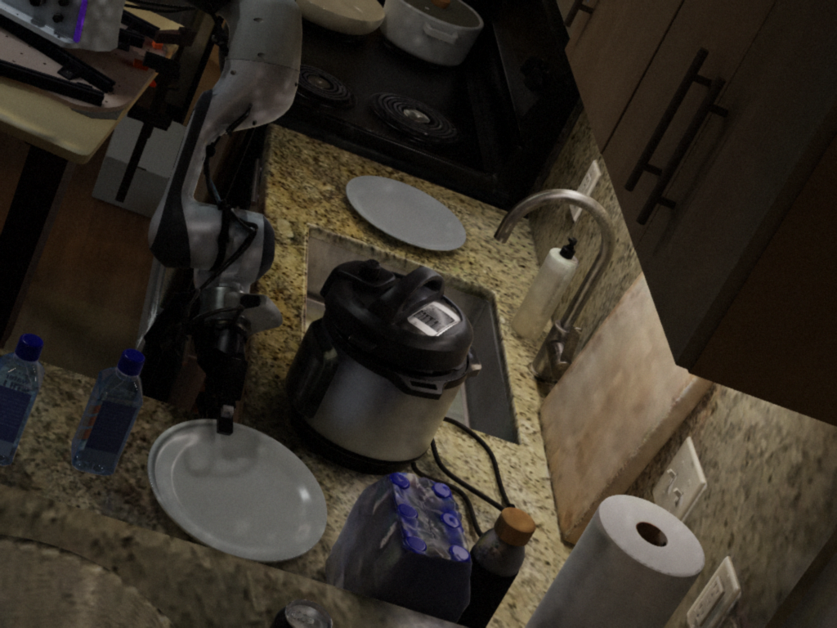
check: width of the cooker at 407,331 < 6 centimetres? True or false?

false

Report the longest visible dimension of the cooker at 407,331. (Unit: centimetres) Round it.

24 centimetres

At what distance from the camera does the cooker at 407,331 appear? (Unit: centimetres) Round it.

225 centimetres

